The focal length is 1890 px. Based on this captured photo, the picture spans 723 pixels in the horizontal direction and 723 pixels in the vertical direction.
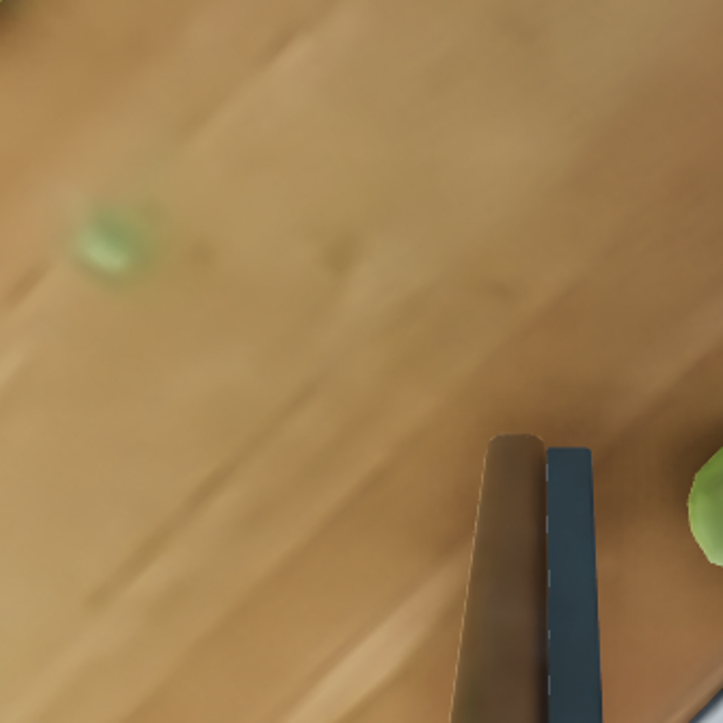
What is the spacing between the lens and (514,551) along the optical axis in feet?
0.385

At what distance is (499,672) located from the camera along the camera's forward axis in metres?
0.109

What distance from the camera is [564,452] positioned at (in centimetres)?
12.6

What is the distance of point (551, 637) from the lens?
0.112 m

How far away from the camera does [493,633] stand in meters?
0.112

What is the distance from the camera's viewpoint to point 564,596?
0.115m

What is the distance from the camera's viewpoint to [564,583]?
4.56 inches
